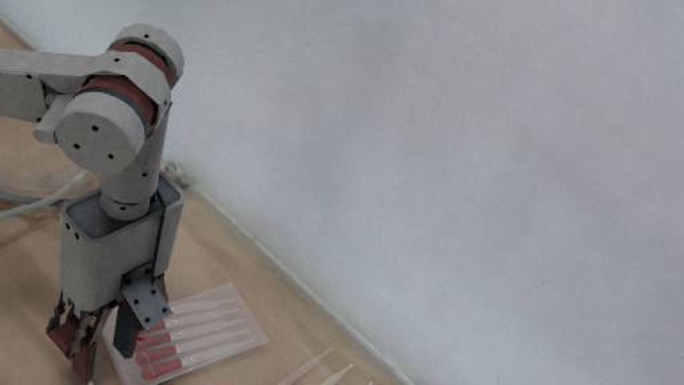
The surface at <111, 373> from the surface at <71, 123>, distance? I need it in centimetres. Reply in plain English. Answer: About 39.2cm, straight-line.
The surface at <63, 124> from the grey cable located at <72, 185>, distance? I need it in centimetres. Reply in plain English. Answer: About 44.3cm, straight-line.
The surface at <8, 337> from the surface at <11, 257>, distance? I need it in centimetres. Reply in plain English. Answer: About 9.5cm, straight-line.
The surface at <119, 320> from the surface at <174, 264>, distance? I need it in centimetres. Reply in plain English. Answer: About 16.7cm, straight-line.
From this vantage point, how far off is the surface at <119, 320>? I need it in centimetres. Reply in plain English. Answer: Its depth is about 74.8cm.
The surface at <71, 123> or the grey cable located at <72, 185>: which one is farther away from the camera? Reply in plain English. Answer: The grey cable located at <72, 185>, it's more distant.
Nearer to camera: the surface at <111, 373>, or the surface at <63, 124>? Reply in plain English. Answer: the surface at <63, 124>
